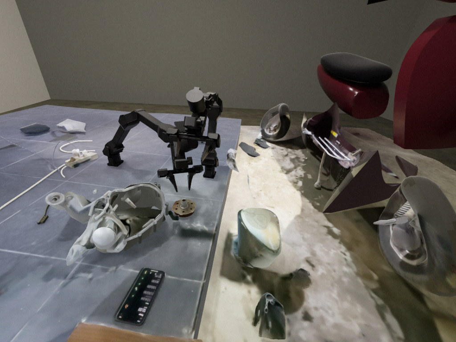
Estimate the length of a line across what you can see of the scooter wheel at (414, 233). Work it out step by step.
Actual span ≈ 45.5 cm
Endpoints: (414, 165), (414, 283)
Span in pixels = 283 - 165 = 118 px
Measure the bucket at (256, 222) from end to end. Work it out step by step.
Actual span ≈ 23.8 cm
Endpoints: (258, 208), (258, 267)
Span in pixels = 267 - 208 = 59 px
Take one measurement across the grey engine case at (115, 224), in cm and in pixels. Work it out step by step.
Actual span ≈ 19.9 cm
Endpoints: (107, 191), (122, 249)
Span in pixels = sqrt((122 - 107)^2 + (249 - 191)^2) = 60 px
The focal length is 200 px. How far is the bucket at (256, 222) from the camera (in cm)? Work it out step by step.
Depth = focal length * actual span / span in pixels = 200 * 23.8 / 59 = 80.7 cm
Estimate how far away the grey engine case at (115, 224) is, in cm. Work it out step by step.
Depth = focal length * actual span / span in pixels = 200 * 19.9 / 60 = 66.3 cm
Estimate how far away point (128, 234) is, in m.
0.647
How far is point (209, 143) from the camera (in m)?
0.675
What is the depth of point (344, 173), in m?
1.218
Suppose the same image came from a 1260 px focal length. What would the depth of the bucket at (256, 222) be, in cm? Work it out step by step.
Depth = focal length * actual span / span in pixels = 1260 * 23.8 / 59 = 508.3 cm
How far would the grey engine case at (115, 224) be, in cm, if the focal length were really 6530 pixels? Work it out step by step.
Depth = focal length * actual span / span in pixels = 6530 * 19.9 / 60 = 2165.8 cm
